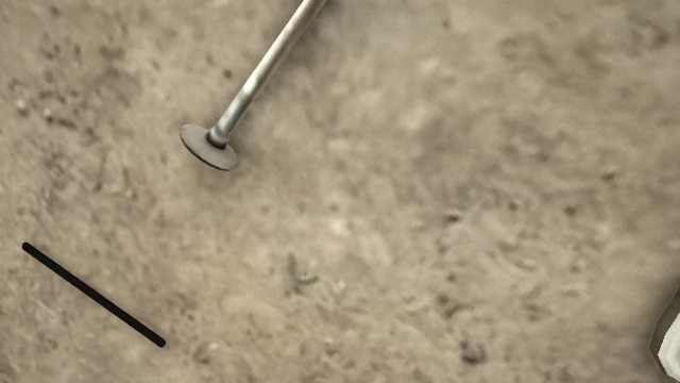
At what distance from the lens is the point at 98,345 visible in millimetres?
386

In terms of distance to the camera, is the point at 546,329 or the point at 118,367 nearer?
the point at 546,329

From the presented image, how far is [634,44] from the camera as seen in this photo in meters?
0.23

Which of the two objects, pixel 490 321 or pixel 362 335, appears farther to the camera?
pixel 362 335

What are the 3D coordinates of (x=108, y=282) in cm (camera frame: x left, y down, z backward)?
(15.4, 6.0, -36.6)

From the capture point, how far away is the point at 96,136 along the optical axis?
0.34m

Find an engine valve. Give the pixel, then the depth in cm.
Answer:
(223, 156), 28.7 cm

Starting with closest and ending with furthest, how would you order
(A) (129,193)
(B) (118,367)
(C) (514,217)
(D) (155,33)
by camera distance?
(C) (514,217) → (D) (155,33) → (A) (129,193) → (B) (118,367)

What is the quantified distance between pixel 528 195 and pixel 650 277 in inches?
2.64

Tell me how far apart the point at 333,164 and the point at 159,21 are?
0.12 meters

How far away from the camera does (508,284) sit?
0.28 meters

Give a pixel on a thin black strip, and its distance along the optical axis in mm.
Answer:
[64, 273], 374 mm

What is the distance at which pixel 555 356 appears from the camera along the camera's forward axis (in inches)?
11.12

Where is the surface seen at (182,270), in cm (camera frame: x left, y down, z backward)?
(9.9, 4.9, -34.4)

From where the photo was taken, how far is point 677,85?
232 mm

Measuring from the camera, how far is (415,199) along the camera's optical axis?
28.2 cm

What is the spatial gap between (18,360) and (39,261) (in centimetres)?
9.7

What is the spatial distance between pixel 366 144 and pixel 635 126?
124 mm

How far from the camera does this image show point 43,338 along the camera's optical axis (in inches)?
15.84
